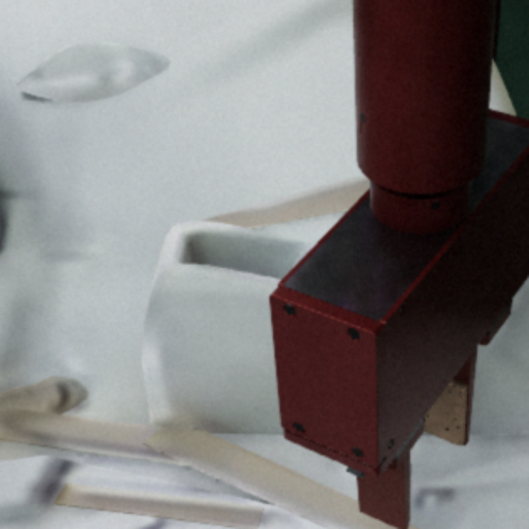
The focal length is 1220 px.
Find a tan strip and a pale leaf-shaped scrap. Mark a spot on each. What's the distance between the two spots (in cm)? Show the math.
Tan strip: pixel (245, 467), depth ≈ 64.2 cm
Pale leaf-shaped scrap: pixel (69, 69), depth ≈ 94.3 cm
Gap in the image plane ≈ 31.3 cm
Depth gap = 94.3 - 64.2 = 30.1 cm
Total distance = √(gap in the image plane² + depth gap²) = √(31.3² + 30.1²) = 43.4 cm
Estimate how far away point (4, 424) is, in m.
0.675
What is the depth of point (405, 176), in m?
0.420
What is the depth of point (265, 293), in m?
0.615
